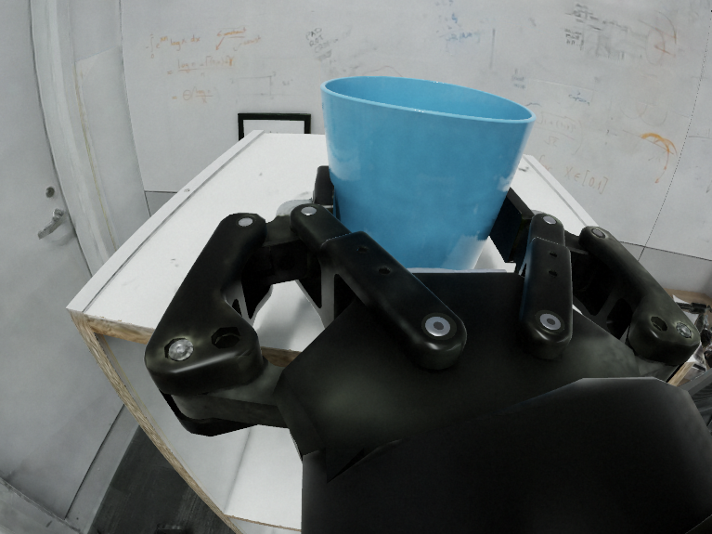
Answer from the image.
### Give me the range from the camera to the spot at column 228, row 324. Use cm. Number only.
6.9

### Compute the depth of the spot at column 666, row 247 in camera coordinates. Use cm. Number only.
120.5

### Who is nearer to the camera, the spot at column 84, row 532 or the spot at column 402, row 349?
spot at column 402, row 349

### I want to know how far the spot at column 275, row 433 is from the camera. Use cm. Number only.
40.4

